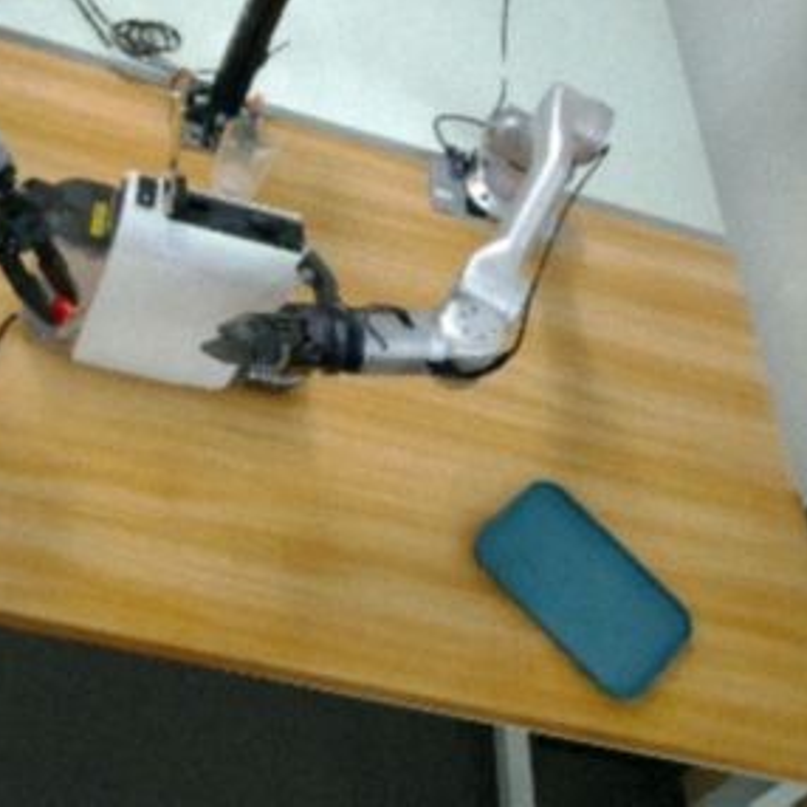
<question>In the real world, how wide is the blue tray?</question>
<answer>Roughly 0.24 m</answer>
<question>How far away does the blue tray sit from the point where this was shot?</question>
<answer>Roughly 1.58 m</answer>
